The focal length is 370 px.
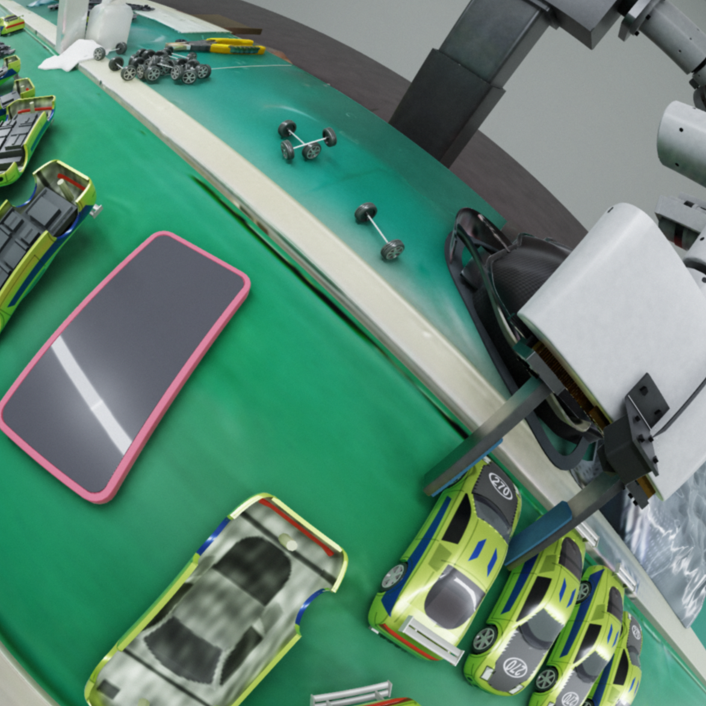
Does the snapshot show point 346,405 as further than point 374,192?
No

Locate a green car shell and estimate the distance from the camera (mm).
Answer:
[201,618], 132 mm

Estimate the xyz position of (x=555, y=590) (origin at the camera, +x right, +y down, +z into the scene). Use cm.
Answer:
(13.0, 15.1, 17.5)

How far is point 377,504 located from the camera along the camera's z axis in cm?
20.3

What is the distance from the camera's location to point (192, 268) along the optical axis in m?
0.217

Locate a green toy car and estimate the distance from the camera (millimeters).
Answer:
(428, 628), 146 millimeters

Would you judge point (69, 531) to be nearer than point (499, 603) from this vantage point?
Yes

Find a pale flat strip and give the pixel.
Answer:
(162, 16)

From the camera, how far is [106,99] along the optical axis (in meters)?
0.283

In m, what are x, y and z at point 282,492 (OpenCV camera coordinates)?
(-0.038, 0.075, 0.185)

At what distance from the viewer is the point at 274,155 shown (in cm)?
31.9

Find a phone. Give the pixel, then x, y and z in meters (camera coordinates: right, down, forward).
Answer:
(130, 368), at (-0.118, 0.008, 0.171)

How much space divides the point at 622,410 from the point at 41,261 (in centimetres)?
32.9

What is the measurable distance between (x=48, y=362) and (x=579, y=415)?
0.378 metres

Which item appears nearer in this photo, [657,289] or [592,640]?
[657,289]

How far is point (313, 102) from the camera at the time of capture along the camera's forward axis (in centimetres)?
42.7

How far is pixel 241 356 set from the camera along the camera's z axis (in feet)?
0.702

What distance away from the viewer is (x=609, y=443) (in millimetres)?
139

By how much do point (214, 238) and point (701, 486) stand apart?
0.651 metres

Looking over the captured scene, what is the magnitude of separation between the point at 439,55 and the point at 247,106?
0.415m

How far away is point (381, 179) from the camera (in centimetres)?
37.5
